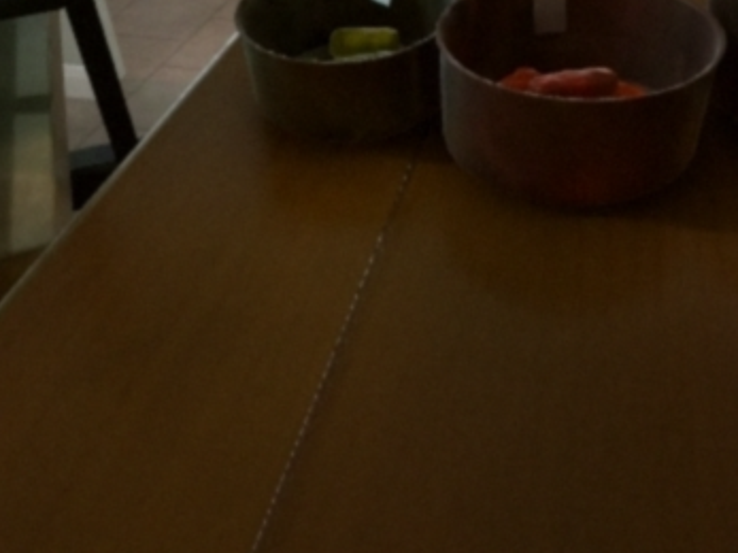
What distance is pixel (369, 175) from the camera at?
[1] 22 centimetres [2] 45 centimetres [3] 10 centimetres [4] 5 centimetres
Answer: 1
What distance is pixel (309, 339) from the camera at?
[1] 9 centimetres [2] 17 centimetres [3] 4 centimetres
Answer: 2
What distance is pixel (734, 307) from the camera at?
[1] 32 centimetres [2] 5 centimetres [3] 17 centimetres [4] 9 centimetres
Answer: 3
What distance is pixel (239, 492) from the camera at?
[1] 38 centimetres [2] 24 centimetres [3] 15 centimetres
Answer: 3
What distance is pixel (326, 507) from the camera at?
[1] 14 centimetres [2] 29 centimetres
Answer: 1
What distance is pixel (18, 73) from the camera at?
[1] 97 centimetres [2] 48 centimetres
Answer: 2
